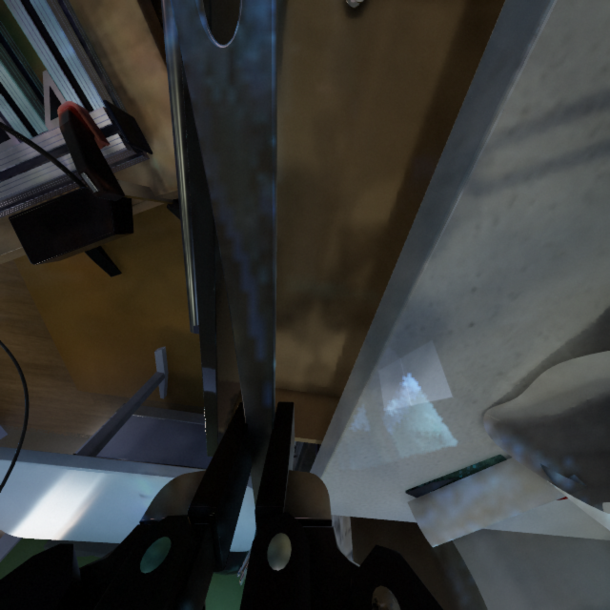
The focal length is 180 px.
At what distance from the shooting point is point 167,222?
94.7 cm

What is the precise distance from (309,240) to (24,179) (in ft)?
1.169

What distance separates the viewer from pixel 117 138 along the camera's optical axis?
0.201 meters

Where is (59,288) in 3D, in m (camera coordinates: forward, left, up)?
(1.109, 1.532, 0.104)

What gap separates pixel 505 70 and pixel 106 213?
0.391 metres

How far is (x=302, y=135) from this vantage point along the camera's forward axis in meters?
0.226

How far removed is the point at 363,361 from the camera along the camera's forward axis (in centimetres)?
18.9

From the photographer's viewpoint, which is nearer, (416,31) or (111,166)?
(416,31)

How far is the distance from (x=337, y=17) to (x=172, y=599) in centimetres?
38.8

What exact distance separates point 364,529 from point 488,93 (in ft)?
2.153

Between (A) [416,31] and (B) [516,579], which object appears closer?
(A) [416,31]

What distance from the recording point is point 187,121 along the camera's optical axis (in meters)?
0.124

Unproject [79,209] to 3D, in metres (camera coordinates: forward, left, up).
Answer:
(0.231, 0.293, 0.125)

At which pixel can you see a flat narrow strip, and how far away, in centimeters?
(471, 469), 23.4 centimeters

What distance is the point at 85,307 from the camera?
116.4cm

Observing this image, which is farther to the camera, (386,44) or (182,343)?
(182,343)

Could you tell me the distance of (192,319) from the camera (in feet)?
0.739

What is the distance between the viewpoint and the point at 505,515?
21.2 centimetres

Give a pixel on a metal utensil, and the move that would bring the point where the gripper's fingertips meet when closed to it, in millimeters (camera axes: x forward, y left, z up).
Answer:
(222, 76), offset (-45, 0, 99)
